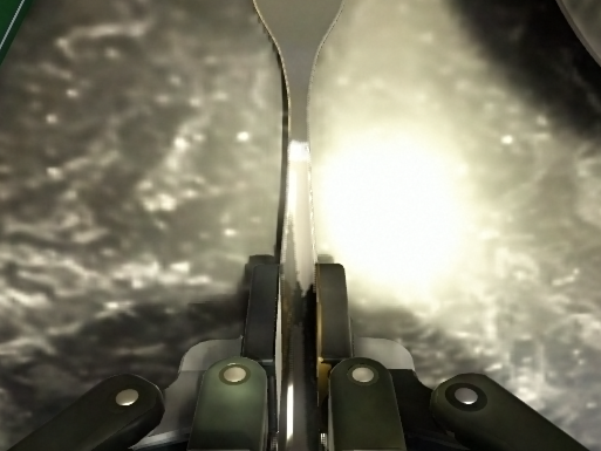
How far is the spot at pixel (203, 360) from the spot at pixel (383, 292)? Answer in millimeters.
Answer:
61 mm
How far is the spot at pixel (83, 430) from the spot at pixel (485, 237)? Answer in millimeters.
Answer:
112 mm
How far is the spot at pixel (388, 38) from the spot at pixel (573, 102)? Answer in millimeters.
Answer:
51 mm
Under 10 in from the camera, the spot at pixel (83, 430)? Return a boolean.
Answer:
true
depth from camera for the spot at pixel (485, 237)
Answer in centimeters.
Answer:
17.1 cm
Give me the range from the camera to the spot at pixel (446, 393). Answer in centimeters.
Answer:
11.3 cm
